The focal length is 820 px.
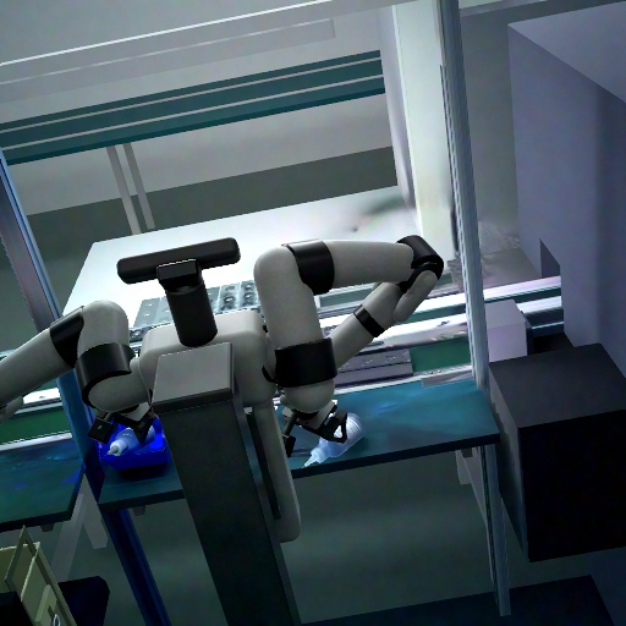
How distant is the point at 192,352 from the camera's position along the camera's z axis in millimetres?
1186

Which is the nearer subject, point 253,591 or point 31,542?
point 253,591

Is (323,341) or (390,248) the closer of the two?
(323,341)

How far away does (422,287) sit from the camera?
4.497 ft

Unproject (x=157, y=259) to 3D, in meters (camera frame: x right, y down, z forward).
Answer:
(-0.225, -0.077, 1.192)

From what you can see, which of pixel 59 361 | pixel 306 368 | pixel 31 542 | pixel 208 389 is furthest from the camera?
pixel 31 542

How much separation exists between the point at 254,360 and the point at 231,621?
1.378 ft

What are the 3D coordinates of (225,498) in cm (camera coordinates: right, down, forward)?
(-12.5, 26.4, 117.7)

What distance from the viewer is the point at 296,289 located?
1231 millimetres

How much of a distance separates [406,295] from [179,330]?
1.303 feet

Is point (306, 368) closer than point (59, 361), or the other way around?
point (306, 368)

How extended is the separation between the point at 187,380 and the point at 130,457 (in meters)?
0.681

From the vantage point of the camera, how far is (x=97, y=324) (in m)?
1.300

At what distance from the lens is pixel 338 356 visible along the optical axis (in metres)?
1.437

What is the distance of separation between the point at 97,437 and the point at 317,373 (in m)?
0.611

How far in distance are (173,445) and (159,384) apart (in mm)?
85

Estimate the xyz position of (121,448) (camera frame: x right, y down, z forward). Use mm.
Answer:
(-401, 283, 1730)

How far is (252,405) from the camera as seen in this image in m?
1.281

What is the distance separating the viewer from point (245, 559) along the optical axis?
1.236 metres

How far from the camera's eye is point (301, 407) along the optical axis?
1253 millimetres

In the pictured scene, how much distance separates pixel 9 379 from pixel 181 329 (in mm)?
331

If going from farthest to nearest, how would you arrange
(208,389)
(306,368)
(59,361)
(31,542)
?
(31,542) → (59,361) → (306,368) → (208,389)

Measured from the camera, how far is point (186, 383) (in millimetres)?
1117
